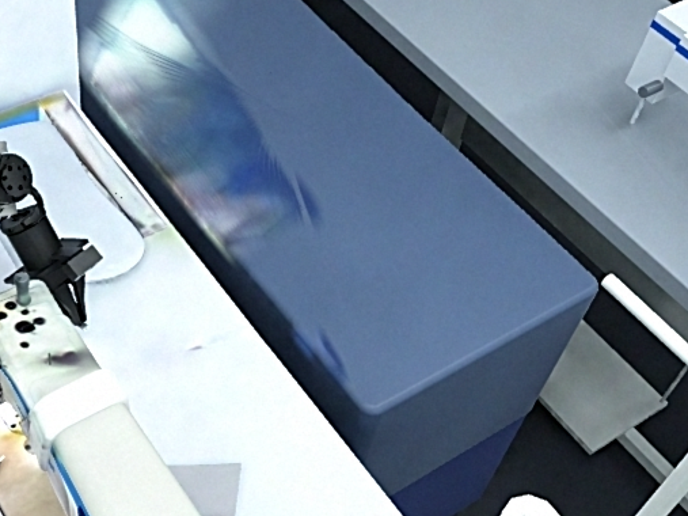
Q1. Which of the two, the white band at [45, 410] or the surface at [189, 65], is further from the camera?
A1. It's the surface at [189, 65].

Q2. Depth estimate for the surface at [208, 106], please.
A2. Somewhere near 1.75 meters.

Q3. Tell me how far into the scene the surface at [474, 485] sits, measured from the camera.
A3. Somewhere near 2.04 meters.

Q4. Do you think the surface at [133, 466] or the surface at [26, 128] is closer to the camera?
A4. Closer: the surface at [133, 466]

